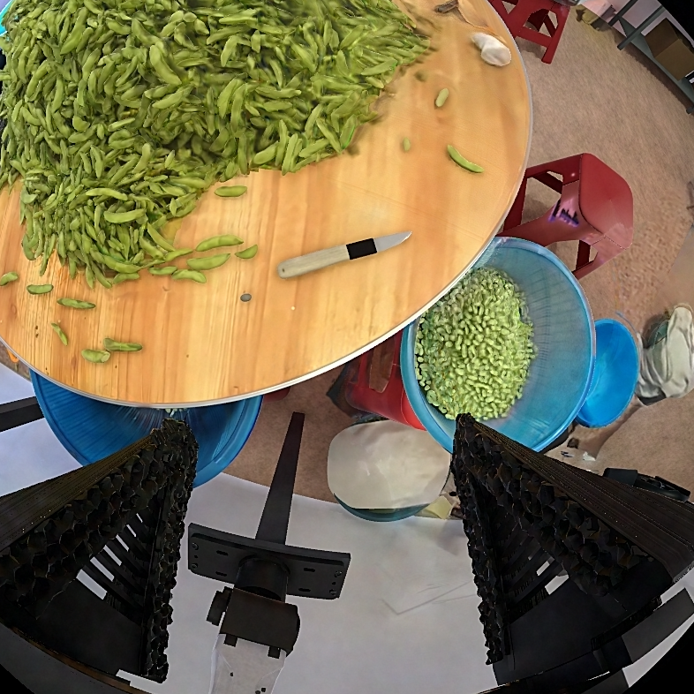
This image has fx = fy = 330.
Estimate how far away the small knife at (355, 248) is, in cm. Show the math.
Physical size ≈ 15.7 cm
Edge pixels: (278, 271), (411, 233)
Size in the image = sqrt((411 - 278)^2 + (271 - 233)^2) = 138 px
Distance from the camera = focal length * physical size / size in the image = 330 * 15.7 / 138 = 37.5 cm
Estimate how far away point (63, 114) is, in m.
0.266
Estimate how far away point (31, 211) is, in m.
0.347
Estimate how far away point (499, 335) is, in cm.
59.0
